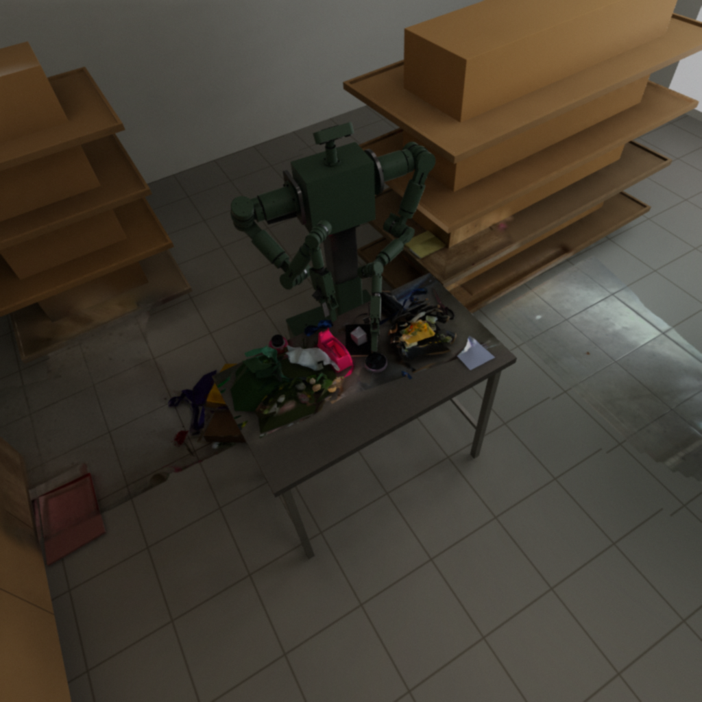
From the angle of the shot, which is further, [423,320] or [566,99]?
[566,99]

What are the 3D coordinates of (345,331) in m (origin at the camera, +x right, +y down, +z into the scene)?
(-0.023, -0.086, 2.352)

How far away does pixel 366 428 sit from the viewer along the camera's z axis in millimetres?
2045

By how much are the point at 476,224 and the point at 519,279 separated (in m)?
0.554

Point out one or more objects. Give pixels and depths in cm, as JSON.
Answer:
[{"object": "yellow green stationery", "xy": [417, 246], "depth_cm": 309.4}, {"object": "bouquet", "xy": [418, 336], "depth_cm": 222.6}, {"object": "purple ribbon", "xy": [204, 386], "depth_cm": 328.6}]

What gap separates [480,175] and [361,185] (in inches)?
36.24

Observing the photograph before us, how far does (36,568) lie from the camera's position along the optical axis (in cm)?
258.9

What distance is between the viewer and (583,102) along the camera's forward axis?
2.548 m

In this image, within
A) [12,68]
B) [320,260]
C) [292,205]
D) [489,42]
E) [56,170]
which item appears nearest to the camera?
[320,260]

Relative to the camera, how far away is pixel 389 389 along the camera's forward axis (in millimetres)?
2150

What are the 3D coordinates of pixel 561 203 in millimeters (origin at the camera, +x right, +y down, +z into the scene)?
(1296, -908, 3276)

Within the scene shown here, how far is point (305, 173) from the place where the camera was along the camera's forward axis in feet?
6.989

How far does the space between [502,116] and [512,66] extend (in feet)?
0.702

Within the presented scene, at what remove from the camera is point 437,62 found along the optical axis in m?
2.429

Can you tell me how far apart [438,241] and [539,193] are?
0.736 meters

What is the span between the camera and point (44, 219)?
112.88 inches

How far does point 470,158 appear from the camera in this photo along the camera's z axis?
106.08 inches

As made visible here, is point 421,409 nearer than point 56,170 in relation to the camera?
Yes
